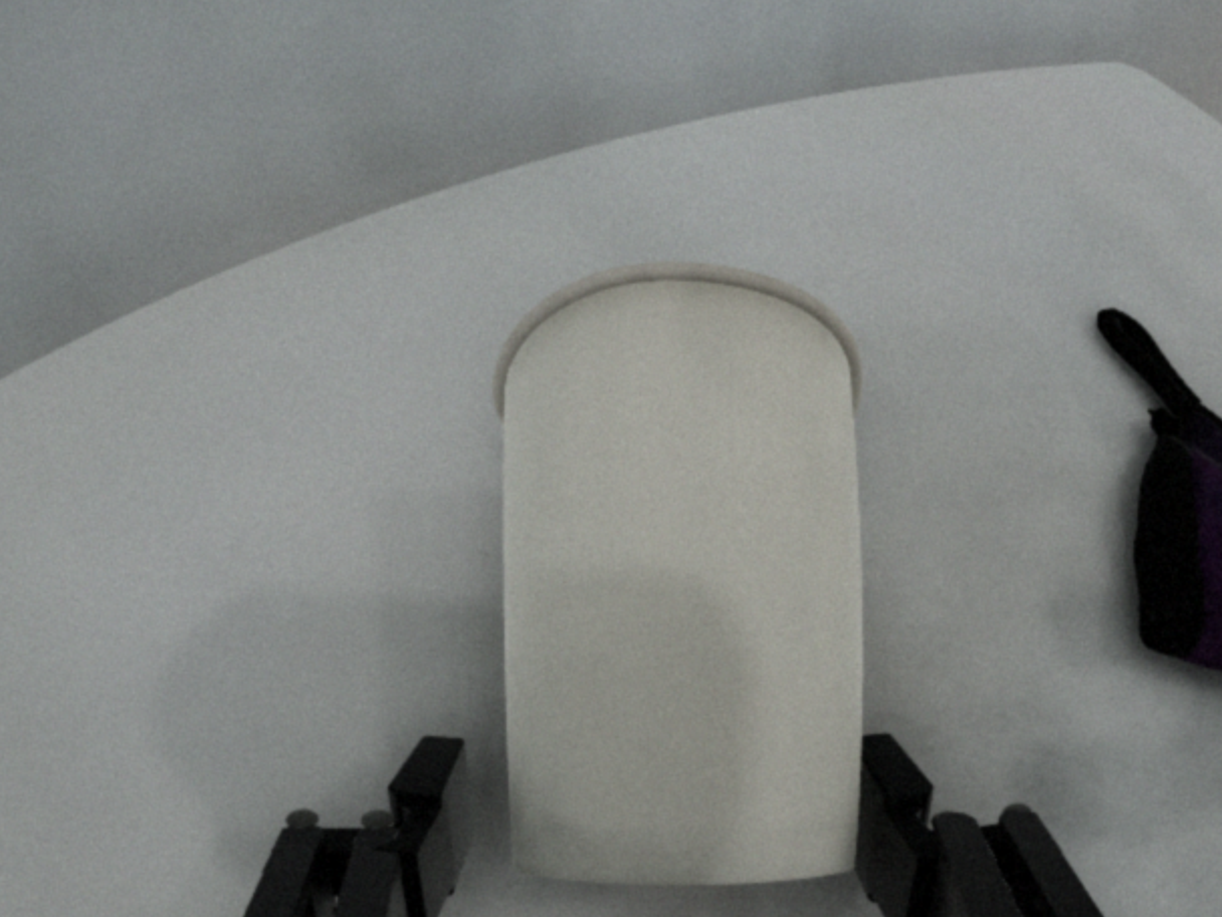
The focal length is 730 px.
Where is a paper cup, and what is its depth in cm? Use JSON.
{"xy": [696, 552], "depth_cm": 9.0}
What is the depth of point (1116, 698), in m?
0.135
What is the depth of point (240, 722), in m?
0.129
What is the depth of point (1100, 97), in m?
0.348
